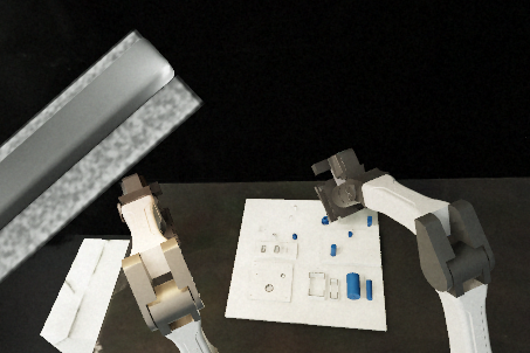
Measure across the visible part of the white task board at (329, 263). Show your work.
Real size: about 38.2 cm
Opposite edges: (236, 256), (381, 268)
Size in the image = sqrt((381 - 236)^2 + (268 - 256)^2) = 145 px
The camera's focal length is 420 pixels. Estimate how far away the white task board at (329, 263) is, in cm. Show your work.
Depth = focal length * real size / size in the image = 420 * 38.2 / 145 = 110.6 cm
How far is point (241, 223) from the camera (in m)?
1.231
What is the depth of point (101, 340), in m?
1.049
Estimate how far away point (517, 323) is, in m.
0.933
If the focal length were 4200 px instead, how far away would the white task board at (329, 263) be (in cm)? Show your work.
Depth = focal length * real size / size in the image = 4200 * 38.2 / 145 = 1106.5 cm
